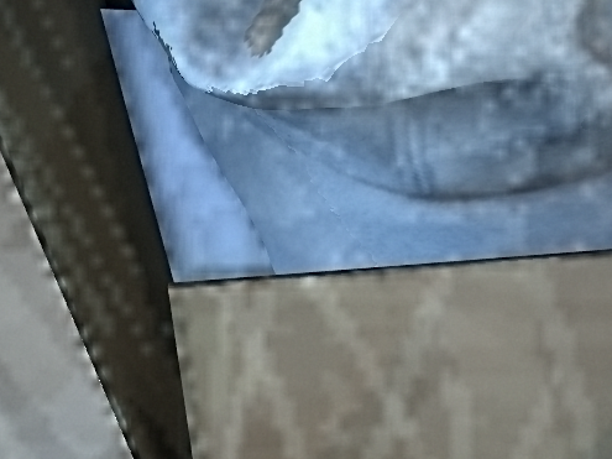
[request] How far is point (x=442, y=379) from where the picture was taken, in millimeters?
[reply] 133
[request] Judging from the image, how far is point (x=529, y=420) from point (x=254, y=137), in millimeters?
[reply] 106
[request] In this image, is point (x=529, y=420) over 60 millimeters away from the camera? Write 1 for yes and 0 for no.
[reply] 1
[request] how about point (x=595, y=105), is it farther than 300 millimeters from the camera
Write 1 for yes and 0 for no.
[reply] 0
